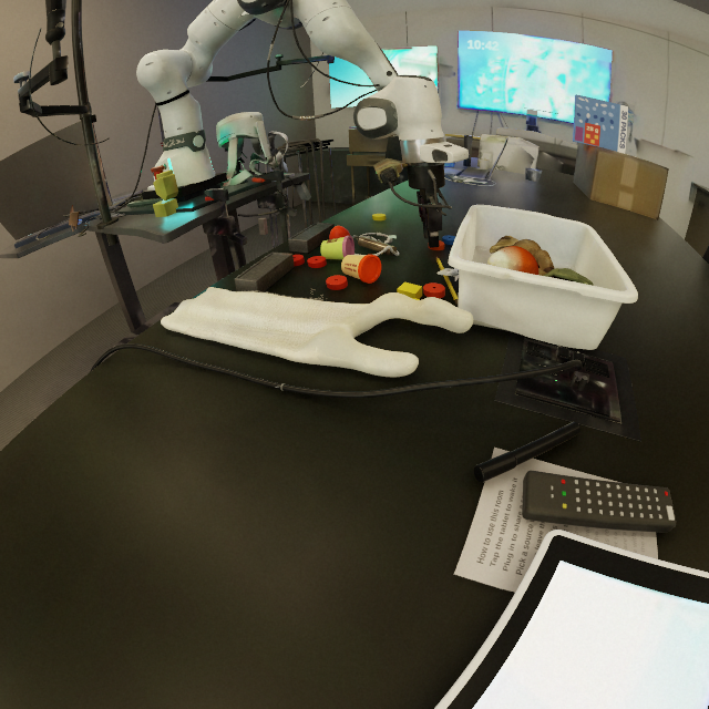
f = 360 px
Q1. Of the black cable at [418, 388] and the cardboard box at [596, 164], which is a longer way from the camera?
A1. the cardboard box

Q2. Find the distance between the black pen at [509, 460] and the camera. Answer in inches.
A2. ~11.6 inches

Q3. Tell me the distance from the viewpoint to the remote at [627, 499]. Answer in inches.
A3. ~9.5 inches

Q4. quick q: the point at [10, 528] under 20 inches from the cam? Yes or no?
A4. yes

Q5. how far is the remote at [627, 499] from the point at [111, 275] in real life
Answer in inches.
A5. ~71.0 inches

